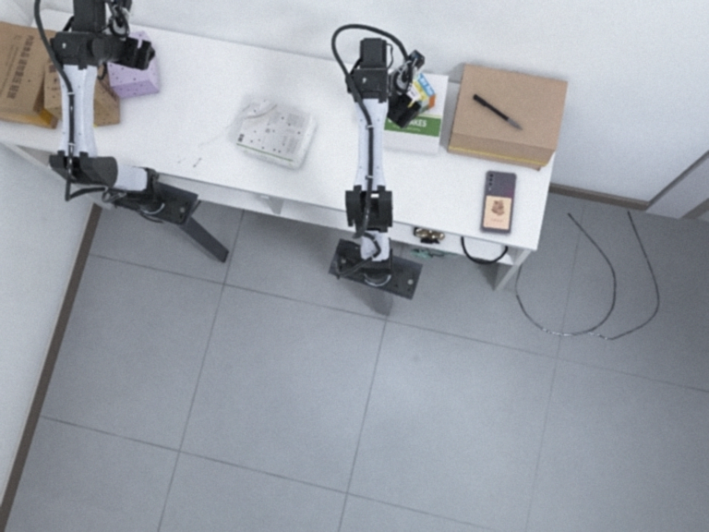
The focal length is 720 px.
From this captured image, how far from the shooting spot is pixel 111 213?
105.12 inches

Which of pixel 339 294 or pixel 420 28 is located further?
pixel 339 294

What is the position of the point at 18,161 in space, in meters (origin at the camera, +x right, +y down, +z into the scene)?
(-0.991, -0.308, 2.126)

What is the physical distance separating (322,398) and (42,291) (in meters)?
1.01

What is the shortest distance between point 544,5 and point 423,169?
0.53m

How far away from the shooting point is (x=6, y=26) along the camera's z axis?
74.79 inches

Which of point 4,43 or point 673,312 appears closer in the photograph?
point 4,43

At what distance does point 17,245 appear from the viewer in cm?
221.1

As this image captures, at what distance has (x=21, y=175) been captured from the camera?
2.16 metres

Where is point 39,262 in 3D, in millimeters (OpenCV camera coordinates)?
(-1028, -11, 2355)

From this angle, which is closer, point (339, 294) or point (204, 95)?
point (204, 95)

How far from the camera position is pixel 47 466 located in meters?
2.50

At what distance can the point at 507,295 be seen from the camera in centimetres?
250.7

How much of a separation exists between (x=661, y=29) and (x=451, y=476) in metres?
1.53

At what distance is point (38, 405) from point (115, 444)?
30.6cm

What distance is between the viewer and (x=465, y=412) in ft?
8.01

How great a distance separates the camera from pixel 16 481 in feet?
8.13
